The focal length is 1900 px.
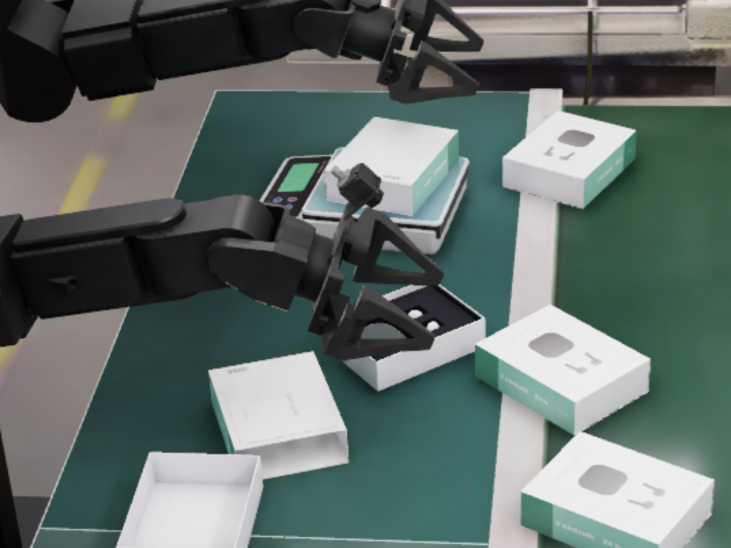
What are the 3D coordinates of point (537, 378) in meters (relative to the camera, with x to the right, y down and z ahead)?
(0.152, 0.093, 1.688)

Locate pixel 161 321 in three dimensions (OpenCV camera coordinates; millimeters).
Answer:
(-200, 47, 1867)

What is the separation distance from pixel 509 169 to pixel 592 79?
1.102 ft

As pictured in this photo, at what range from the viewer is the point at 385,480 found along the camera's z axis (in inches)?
64.30

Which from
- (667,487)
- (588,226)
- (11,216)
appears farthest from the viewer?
(588,226)

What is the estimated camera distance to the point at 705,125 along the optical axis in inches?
85.38

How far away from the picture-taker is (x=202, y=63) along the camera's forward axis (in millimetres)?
2028

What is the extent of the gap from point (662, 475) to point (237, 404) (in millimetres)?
377

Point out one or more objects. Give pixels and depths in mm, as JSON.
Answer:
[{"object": "white box lid", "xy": [174, 536], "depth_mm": 1580}]

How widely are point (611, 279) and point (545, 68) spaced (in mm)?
505

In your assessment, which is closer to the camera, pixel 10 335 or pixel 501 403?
pixel 10 335

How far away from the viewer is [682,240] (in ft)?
6.415

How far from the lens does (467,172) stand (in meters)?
2.045

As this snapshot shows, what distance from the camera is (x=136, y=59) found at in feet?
6.620

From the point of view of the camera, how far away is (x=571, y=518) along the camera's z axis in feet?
5.027

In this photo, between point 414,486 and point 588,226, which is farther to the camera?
point 588,226

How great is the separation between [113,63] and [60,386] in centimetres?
119.7

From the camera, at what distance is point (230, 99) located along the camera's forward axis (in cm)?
227.7
